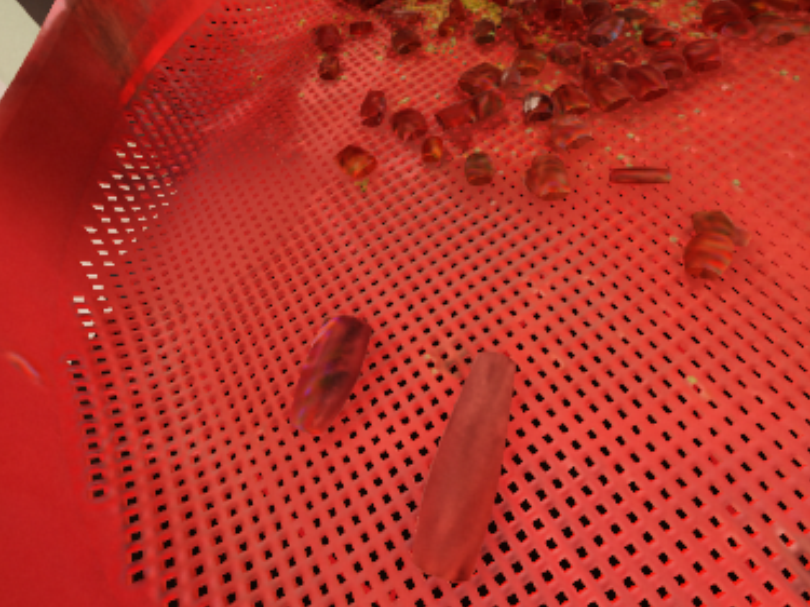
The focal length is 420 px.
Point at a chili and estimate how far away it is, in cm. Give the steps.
Location: (474, 467)
Edges: (438, 578), (494, 352)
Span in the image = sqrt((494 - 438)^2 + (578 - 352)^2) = 233 px
True span ≈ 6.8 cm
Distance = focal length * true span / span in the image = 420 * 6.8 / 233 = 12.3 cm
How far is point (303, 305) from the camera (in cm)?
17.0
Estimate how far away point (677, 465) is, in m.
0.12
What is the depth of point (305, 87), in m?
0.23
